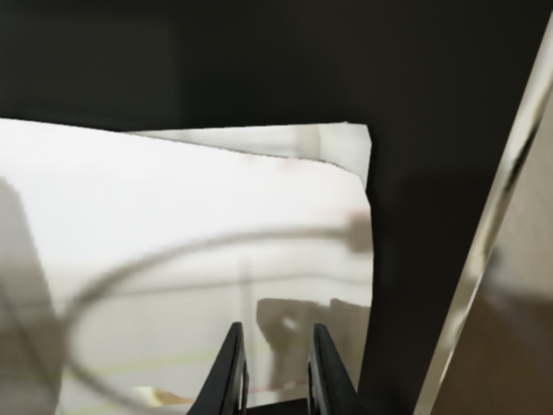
[request] Depth estimate for the spot at x=100, y=253, please. Round it.
[reply] About 11 centimetres
[request] Give the depth of the spot at x=252, y=176 relative to the camera. Round it.
[reply] About 11 centimetres
[request] Which is the far one, the spot at x=518, y=156 or the spot at x=104, y=314?
[reply] The spot at x=518, y=156
[request] Can you measure the spot at x=100, y=253 to the spot at x=208, y=368? Round it.
[reply] About 7 centimetres
[request] Which object lies further away from the lens, the spot at x=132, y=193 or the spot at x=13, y=352?
[reply] The spot at x=13, y=352
